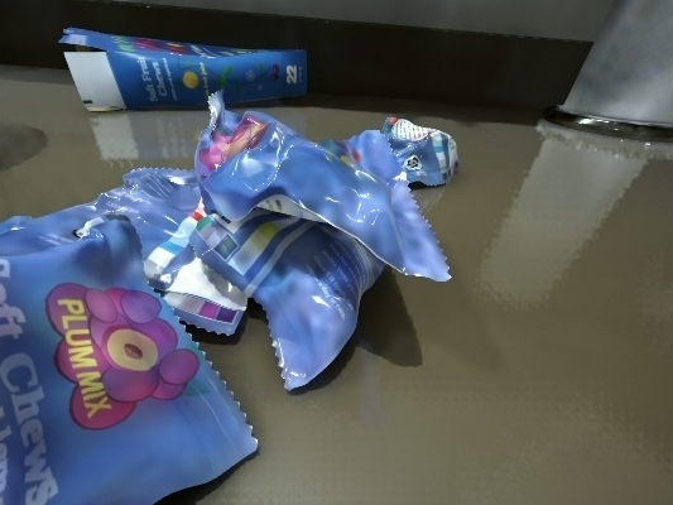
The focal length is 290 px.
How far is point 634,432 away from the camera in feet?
0.24

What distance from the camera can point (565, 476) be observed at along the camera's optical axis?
0.211 feet

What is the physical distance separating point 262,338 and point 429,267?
52mm

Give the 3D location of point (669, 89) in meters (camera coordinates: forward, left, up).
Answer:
(0.363, -0.397, 0.196)

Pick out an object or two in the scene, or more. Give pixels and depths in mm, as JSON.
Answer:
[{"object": "blue snack box", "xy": [110, 77], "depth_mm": 271}, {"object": "blue sachet", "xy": [346, 182], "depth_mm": 66}]

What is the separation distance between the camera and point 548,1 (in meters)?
0.47

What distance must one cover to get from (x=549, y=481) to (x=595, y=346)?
52mm

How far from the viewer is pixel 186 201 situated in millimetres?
113

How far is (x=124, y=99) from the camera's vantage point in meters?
0.28

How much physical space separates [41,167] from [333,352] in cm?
21.4

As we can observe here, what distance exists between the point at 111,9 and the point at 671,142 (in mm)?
843

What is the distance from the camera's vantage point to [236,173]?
61mm

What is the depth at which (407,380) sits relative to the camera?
79 mm

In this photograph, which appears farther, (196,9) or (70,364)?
(196,9)

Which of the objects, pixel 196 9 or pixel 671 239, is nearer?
pixel 671 239

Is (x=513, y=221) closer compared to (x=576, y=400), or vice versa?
(x=576, y=400)

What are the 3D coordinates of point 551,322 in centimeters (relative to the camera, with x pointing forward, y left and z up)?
(10.2, -7.3, -2.4)

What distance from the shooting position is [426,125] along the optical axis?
0.36 meters
